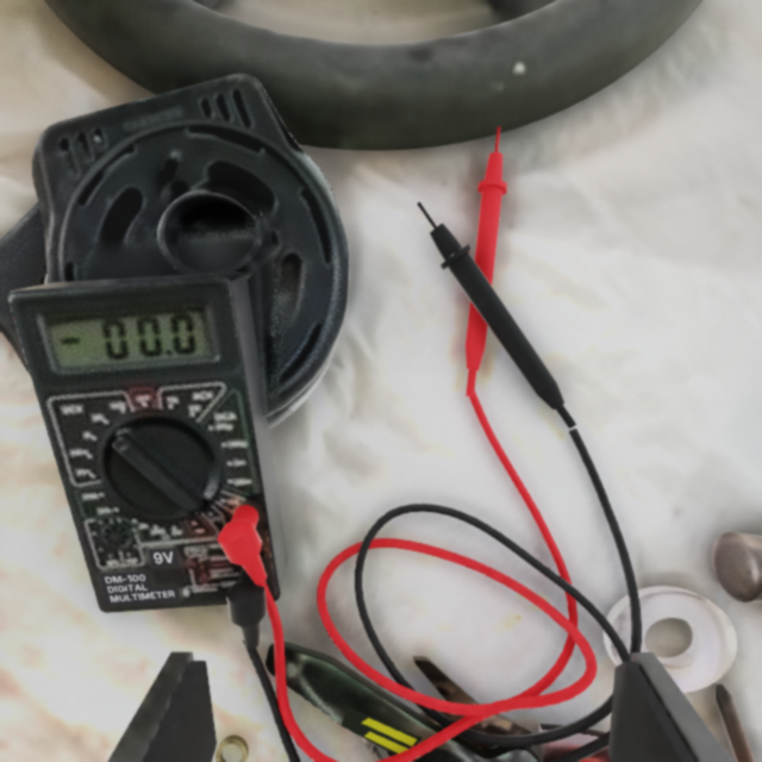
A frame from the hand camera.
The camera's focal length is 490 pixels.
Prompt: Estimate how far the black test probe at column 483, row 303 sits to the left or right of the gripper tips.
Response: Right: 37mm

Prompt: alignment move for the black multimeter?
Response: Left: 84mm and up: 19mm

Prompt: Let me know the depth of the black multimeter.
Response: About 161mm

Prompt: How far must you still advance to be level with the spot at column 317, row 131?
Response: About 167mm

